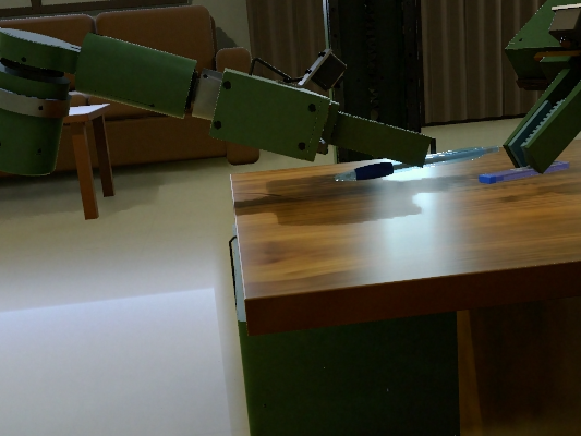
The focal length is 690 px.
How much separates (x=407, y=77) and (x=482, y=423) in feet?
2.068

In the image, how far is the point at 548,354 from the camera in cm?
49.3

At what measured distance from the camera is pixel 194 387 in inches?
47.60

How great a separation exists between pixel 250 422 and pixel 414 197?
489 mm

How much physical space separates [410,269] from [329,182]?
0.240 meters

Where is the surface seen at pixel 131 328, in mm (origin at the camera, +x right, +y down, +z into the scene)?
(-346, 241, 1506)

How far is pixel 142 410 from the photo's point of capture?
1145 millimetres

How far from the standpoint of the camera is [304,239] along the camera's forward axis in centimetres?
39.9

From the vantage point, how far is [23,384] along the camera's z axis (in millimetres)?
1281

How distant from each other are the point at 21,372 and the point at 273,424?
686mm

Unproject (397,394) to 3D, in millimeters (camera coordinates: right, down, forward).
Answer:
(135, 222, 869)

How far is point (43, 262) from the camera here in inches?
82.61

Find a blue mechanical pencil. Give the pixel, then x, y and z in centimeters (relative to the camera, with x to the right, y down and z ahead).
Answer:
(365,174), at (5.8, -3.3, 52.9)

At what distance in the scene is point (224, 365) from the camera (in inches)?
50.57

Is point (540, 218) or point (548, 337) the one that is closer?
point (540, 218)

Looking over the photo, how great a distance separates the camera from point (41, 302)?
68.09 inches

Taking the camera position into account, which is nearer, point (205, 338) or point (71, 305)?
point (205, 338)

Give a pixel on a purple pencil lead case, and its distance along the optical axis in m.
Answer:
(511, 173), 0.454 m

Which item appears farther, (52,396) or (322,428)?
(52,396)
